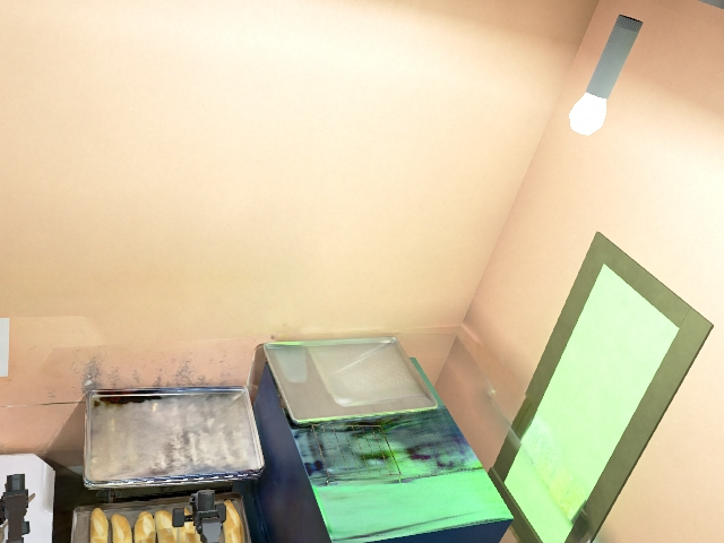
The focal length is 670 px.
Check whether pixel column 223, row 37 lies at a greater depth than the golden baguette seen at column 144, row 529. no
Check whether the silver tray seen at column 365, row 367 lies at a greater depth than pixel column 121, row 160. yes
Check whether pixel column 252, row 382 lies at a greater depth than pixel column 14, row 37. yes
Check whether pixel column 506, row 411 lies at a greater depth than pixel column 67, row 234. yes
I'd like the distance from the camera to pixel column 203, row 34. 2.08 m
Now find how far the silver tray seen at column 365, row 367 is from the golden baguette seen at column 144, row 529. 1.08 m
